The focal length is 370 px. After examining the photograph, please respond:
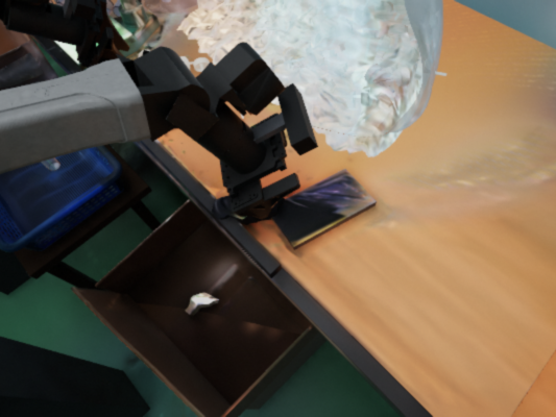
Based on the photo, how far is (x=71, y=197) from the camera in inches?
36.15

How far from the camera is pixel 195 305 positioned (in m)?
0.784

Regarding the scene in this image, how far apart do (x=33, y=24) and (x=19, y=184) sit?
483mm

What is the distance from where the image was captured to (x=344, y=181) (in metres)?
0.636

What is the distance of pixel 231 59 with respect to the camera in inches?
15.94

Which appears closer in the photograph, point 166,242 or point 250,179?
point 250,179

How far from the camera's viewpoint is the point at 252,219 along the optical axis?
60.9 cm

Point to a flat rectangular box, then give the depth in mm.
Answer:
(321, 216), 606 mm

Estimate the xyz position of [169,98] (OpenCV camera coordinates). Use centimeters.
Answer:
(-10.1, -10.3, 35.4)

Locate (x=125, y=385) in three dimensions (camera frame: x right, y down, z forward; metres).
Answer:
(-0.412, 0.480, 1.037)

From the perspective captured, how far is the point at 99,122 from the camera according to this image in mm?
341

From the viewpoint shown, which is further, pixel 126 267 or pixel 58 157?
pixel 58 157

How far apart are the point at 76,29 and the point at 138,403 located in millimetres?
893

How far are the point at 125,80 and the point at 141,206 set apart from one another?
687mm

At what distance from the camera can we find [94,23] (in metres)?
0.638

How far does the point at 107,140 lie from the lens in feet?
1.177

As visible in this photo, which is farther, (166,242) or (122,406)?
(122,406)

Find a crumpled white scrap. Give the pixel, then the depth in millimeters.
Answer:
(199,300), 785 millimeters

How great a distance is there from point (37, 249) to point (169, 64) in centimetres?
66.9
